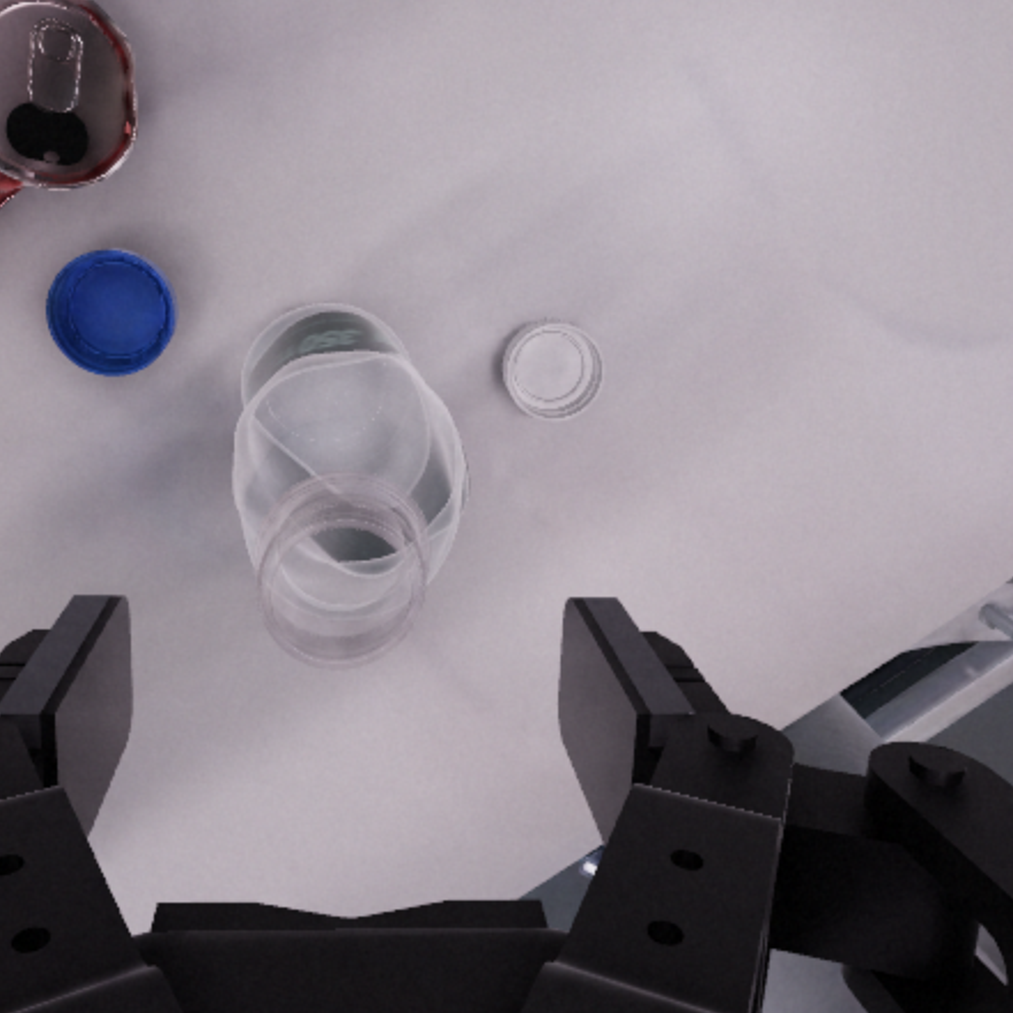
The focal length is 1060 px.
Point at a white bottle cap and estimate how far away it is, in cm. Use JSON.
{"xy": [566, 377], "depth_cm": 35.4}
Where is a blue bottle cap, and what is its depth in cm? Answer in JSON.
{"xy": [86, 299], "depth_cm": 34.1}
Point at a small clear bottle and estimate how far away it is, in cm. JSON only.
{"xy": [343, 396], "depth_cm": 21.6}
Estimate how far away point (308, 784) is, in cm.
38.6
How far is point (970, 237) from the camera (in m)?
0.352
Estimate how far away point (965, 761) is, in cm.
10.5
